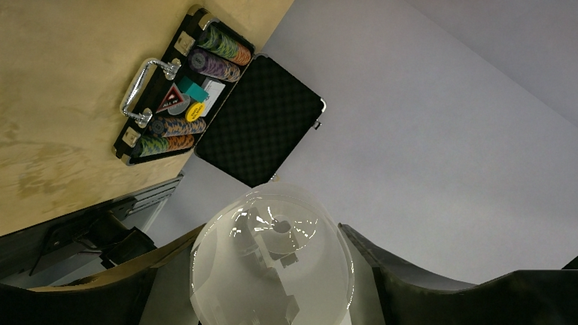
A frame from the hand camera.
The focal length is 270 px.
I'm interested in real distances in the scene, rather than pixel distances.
Query: Calculate the distance from the point at 238,17 to the point at 540,238. Roughly is fine.
Result: 88 cm
Query: camera to the point at 546,257 distance pls
Roughly is fine.
Result: 69 cm
Query: Work out how far the point at 540,238 is from the camera's viewpoint. Roughly is fine.
Result: 69 cm
Query: Please report the distance between the lens and the point at 237,162. Roughly is fine.
Result: 72 cm
